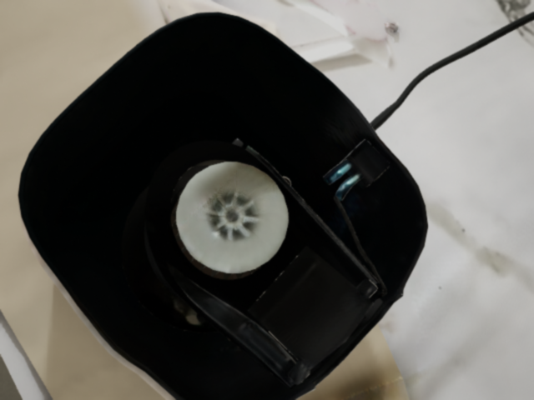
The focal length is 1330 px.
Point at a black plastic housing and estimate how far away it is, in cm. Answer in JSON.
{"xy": [273, 320], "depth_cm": 68.7}
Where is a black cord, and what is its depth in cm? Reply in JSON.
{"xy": [432, 67], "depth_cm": 78.6}
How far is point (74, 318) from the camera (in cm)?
80.8
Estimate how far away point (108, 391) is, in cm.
80.4
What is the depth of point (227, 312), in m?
0.688
